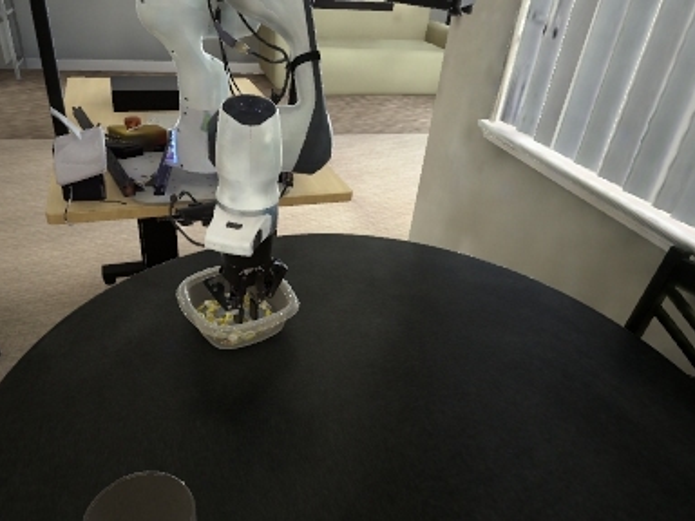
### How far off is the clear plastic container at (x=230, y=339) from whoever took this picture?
Roughly 775 millimetres from the viewpoint.

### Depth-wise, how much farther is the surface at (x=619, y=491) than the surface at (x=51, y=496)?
The surface at (x=619, y=491) is farther by 105 millimetres.

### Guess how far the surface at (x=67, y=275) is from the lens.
I'd estimate 2141 millimetres.

